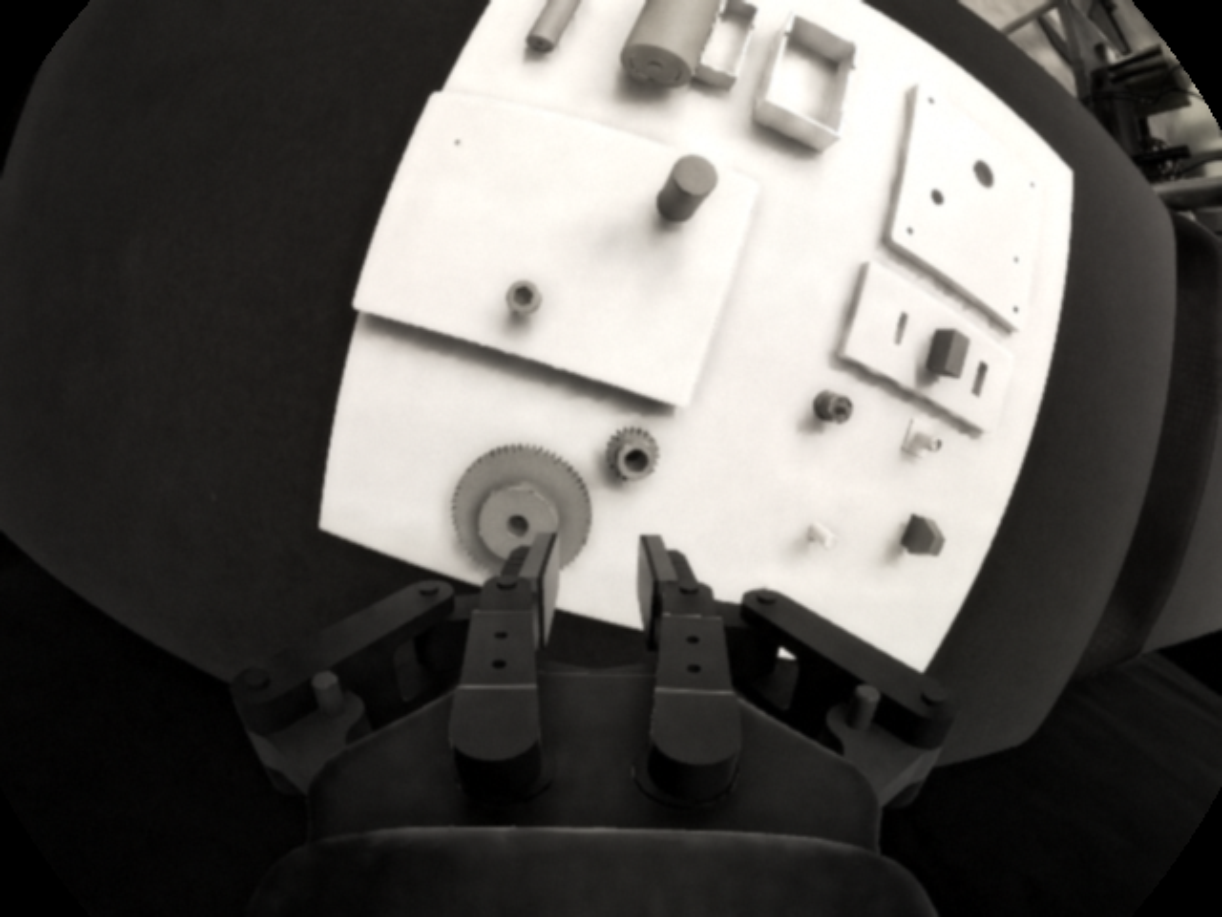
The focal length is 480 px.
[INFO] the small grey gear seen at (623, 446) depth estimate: 19 cm
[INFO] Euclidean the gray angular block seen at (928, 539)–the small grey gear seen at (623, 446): 17 cm
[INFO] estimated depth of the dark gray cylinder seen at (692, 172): 14 cm
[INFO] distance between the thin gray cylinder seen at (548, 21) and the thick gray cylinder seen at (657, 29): 5 cm
